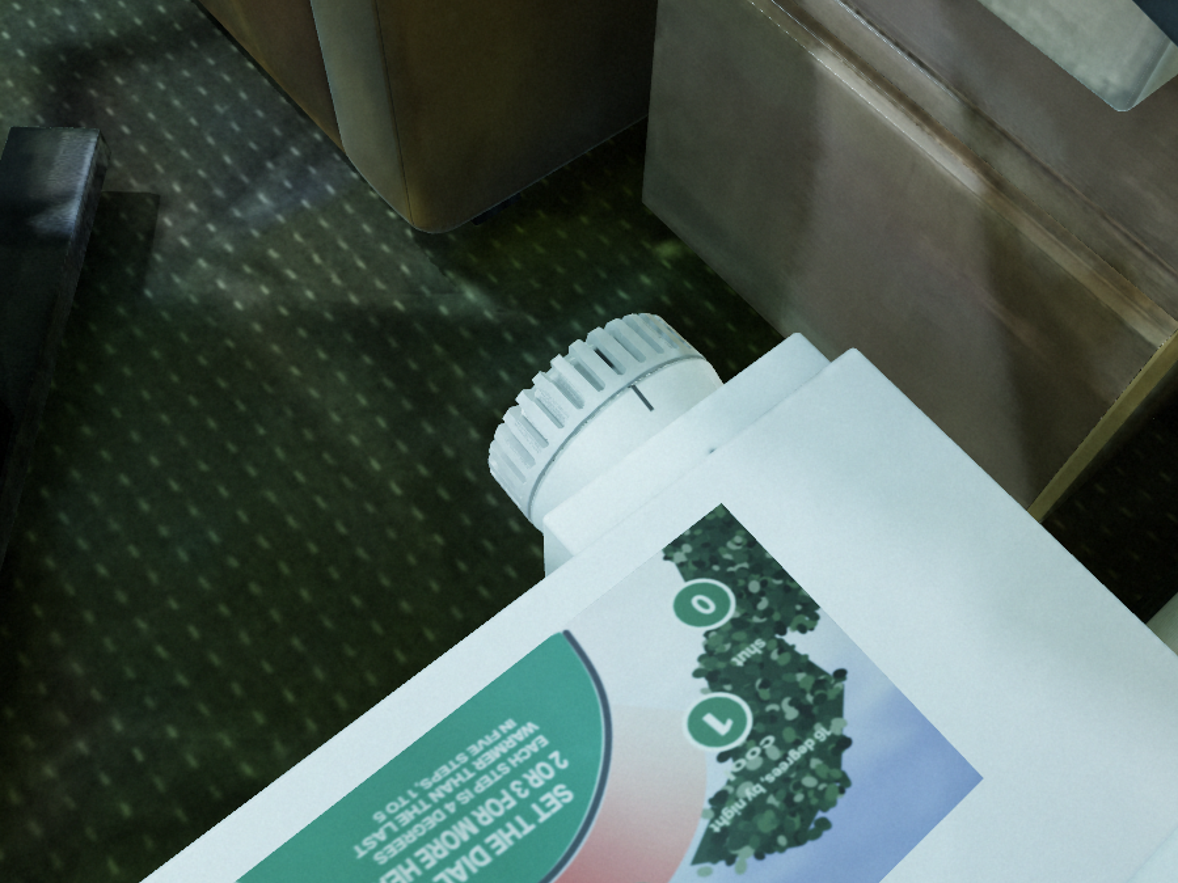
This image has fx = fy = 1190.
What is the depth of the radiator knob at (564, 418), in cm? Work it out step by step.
True span ≈ 5.7 cm
Edges: (497, 481), (668, 324)
Span in the image = √((668 − 497)² + (481 − 324)²) = 232 px
Depth = focal length × true span / span in the image = 1190 × 5.7 / 232 = 29.2 cm
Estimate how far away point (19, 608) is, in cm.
84.0
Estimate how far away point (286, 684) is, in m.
0.830
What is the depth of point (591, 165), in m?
1.054
